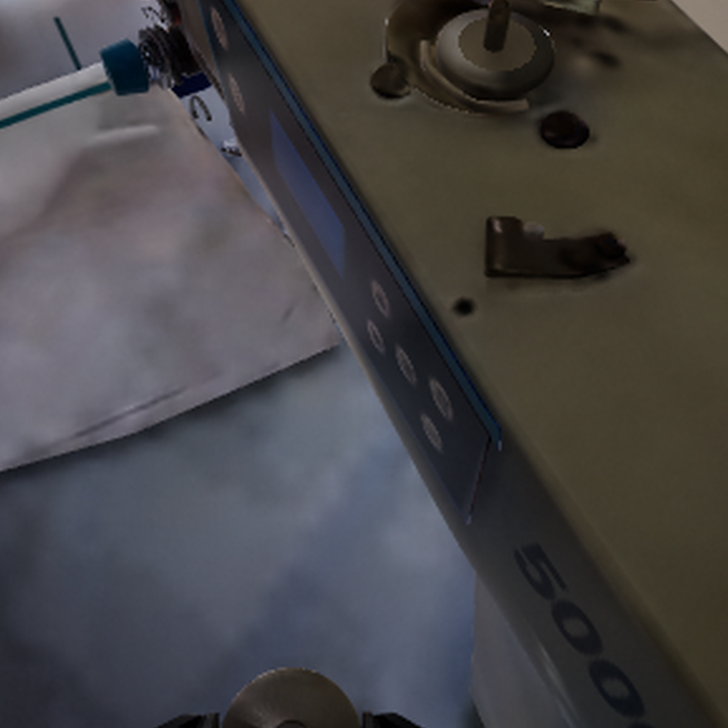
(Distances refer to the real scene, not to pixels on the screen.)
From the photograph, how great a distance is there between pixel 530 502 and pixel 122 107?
37.4 cm

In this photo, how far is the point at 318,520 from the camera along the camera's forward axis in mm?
426

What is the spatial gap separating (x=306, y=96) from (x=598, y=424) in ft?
0.332

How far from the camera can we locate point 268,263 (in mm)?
480

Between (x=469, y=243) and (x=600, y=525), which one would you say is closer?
(x=600, y=525)

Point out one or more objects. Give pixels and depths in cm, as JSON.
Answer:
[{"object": "large white pocket", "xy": [134, 298], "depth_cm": 46.9}]

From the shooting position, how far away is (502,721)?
1.154ft

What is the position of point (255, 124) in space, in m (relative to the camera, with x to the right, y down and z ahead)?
(-0.030, -0.066, 0.293)

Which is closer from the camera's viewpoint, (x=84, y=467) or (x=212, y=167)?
(x=84, y=467)

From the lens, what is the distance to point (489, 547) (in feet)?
0.822

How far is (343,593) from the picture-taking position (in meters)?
0.414

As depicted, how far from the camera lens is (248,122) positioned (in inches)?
11.85

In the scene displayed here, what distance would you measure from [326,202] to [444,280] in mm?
50

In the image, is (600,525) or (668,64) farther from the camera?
(668,64)

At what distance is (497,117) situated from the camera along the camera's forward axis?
24.1cm

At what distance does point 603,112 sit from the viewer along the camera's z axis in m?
0.241

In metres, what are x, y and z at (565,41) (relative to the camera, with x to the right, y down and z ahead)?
(0.048, -0.077, 0.252)

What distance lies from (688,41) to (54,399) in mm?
294
